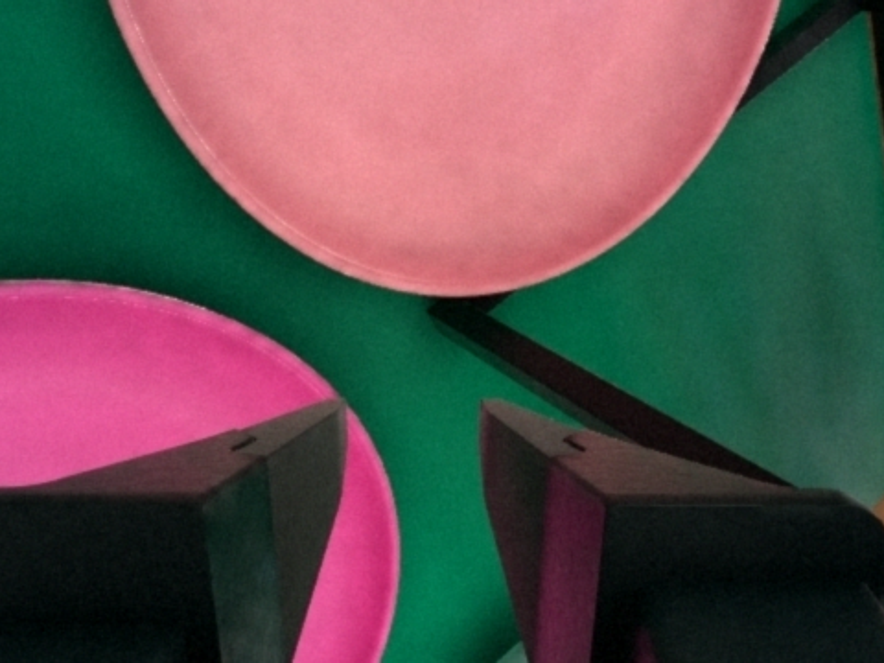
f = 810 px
fingertip approach distance the spot at (321, 623) - 65mm
measured fingertip distance to the spot at (231, 28) - 104mm
offset from gripper axis to the spot at (321, 623) - 31mm to the left, 112mm down
L/R of the spot at (606, 367) w.r.t. gripper - right
